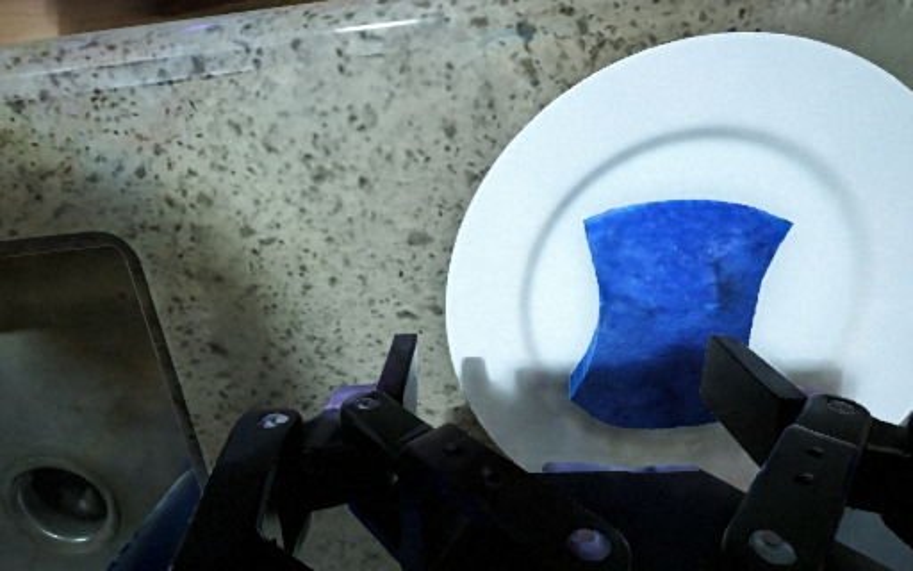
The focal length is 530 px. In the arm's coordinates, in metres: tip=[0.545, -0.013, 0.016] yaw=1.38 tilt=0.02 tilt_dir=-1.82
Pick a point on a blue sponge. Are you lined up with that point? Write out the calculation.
Blue sponge: pixel (721, 266)
Spot straight below the gripper: (531, 276)
Offset right in the image: about 0.075 m
Offset up in the image: about 0.011 m
Image right, in the arm's axes = (cos(yaw), sin(yaw)) = (cos(1.38), sin(1.38)) = (0.190, 0.982)
Image up, in the arm's axes = (-sin(yaw), cos(yaw)) = (-0.982, 0.190)
Move = offset right * image right + offset up * image up = 0.075 * (0.190, 0.982) + 0.011 * (-0.982, 0.190) = (0.003, 0.076) m
Target = tip + move = (0.545, -0.013) + (0.003, 0.076) = (0.548, 0.063) m
Length of the move = sqrt(0.003^2 + 0.076^2) = 0.076 m
Lined up (within 0.02 m)? 0.076 >= 0.02, so no
